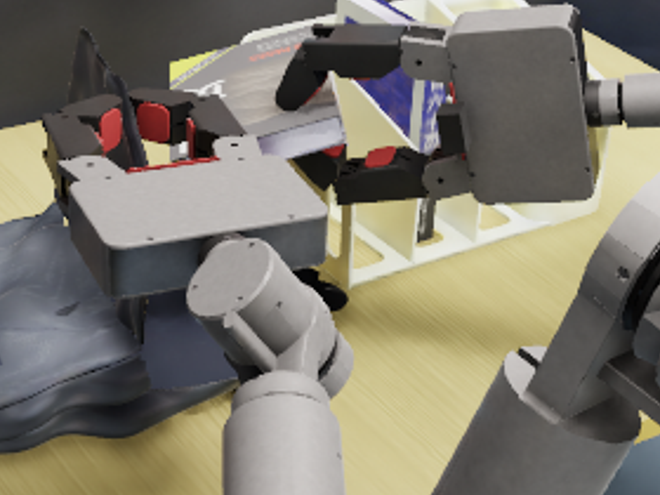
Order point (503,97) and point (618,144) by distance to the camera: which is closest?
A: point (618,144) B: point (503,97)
B: point (503,97)
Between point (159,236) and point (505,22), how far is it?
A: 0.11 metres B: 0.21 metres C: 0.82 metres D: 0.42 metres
D: 0.42 metres
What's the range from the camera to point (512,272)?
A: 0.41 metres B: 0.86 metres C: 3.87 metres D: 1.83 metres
D: 1.83 metres
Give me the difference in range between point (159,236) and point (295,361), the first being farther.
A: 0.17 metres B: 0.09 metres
A: 0.17 metres
